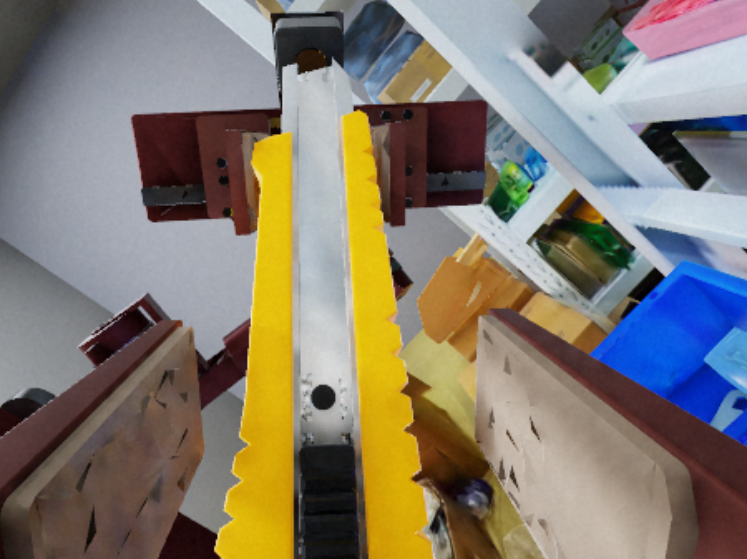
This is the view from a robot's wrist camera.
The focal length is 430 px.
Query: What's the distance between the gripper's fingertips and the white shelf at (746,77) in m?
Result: 0.303
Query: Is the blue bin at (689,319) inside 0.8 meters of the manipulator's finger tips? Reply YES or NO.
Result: YES
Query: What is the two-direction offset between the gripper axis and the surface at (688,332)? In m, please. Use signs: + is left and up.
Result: [-0.286, -0.084]
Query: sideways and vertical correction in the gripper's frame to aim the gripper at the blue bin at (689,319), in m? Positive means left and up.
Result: [-0.285, -0.073]
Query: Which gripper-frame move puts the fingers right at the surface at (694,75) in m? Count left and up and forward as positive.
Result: [-0.236, 0.101, 0.216]
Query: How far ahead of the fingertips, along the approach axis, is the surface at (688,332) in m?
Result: 0.248
